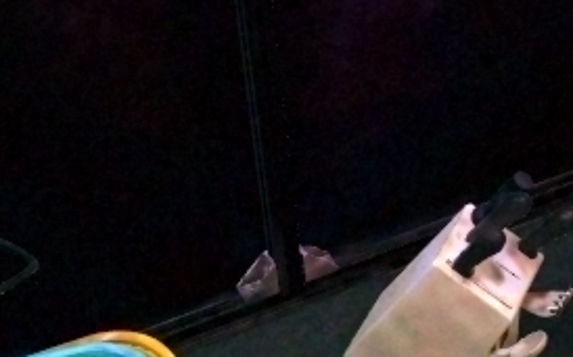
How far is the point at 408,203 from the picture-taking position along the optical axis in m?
1.093

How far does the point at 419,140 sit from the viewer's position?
1.060m

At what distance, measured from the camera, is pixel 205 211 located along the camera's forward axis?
3.322ft

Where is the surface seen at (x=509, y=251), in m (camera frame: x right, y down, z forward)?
(0.152, 0.050, 0.933)

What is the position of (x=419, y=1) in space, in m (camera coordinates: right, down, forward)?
(0.095, -0.127, 0.983)

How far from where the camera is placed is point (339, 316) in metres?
1.066

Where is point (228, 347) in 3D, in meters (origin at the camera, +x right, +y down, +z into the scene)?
(-0.043, 0.128, 1.052)

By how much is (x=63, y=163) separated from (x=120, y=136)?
0.136 ft

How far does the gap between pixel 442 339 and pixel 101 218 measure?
252 mm

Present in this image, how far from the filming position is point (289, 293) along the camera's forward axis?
41.90 inches

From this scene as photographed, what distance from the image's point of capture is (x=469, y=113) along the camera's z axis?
1065 millimetres

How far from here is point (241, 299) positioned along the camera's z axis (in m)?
1.064

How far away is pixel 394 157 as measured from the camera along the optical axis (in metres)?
1.059

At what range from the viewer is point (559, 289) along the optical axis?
1.065 meters
